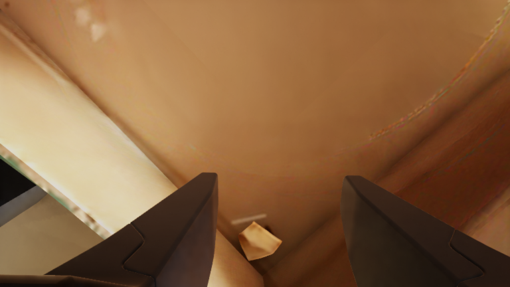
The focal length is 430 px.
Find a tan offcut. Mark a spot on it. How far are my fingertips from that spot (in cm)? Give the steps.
Where the fingertips would meet: pixel (279, 193), depth ≈ 11.1 cm
Tan offcut: pixel (254, 236), depth ≈ 21.4 cm
Forward = object depth − fingertip depth = 21.4 − 11.1 = 10.3 cm
Right of the fingertips ≈ -0.7 cm
Down from the fingertips ≈ 3.3 cm
Total distance = √(forward² + right² + down²) = √(10.3² + (-0.7)² + 3.3²) = 10.8 cm
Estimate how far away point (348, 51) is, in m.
0.197
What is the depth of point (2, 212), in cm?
51.8
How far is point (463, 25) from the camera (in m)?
0.192
